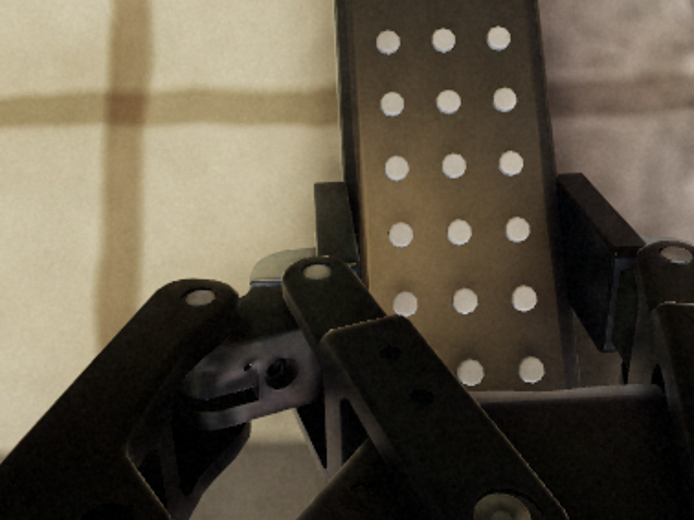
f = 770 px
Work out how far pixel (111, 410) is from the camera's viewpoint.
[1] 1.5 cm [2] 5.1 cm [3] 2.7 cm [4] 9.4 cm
[4]
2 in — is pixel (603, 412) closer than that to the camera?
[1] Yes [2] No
[2]
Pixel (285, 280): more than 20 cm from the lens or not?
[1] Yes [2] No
[2]
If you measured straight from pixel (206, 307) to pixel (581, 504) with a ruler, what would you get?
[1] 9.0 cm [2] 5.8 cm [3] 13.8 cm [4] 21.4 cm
[2]
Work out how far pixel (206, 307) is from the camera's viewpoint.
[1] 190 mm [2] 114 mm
[2]
